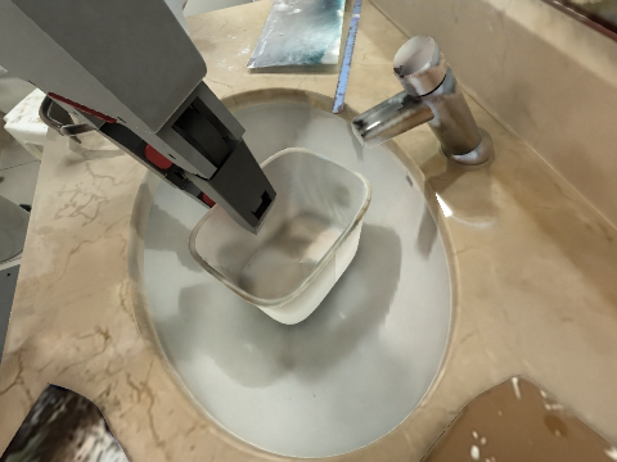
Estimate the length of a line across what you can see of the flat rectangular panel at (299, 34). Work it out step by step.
Actual size: about 12.7 cm
Opposite edges: (261, 34), (341, 34)
Size in the image = 341 - 261 = 80 px
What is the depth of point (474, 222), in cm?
27.2
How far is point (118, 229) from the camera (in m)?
0.29
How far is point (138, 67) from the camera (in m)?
0.13
